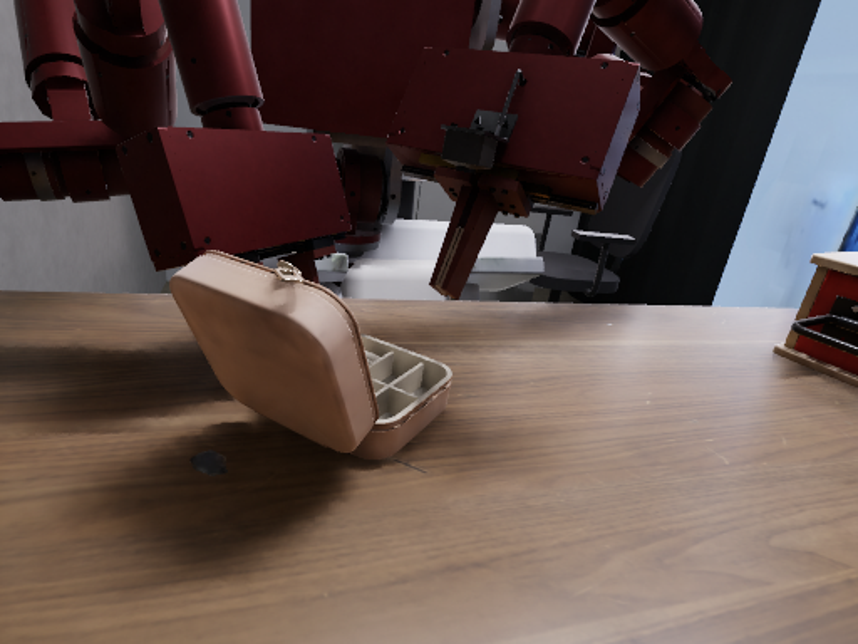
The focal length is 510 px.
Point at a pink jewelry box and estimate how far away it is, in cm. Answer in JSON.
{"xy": [300, 329], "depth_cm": 20.9}
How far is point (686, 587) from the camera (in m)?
0.244
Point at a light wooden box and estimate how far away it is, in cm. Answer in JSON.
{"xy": [843, 262], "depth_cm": 49.7}
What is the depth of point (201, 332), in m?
0.259
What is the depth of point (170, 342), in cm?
40.1
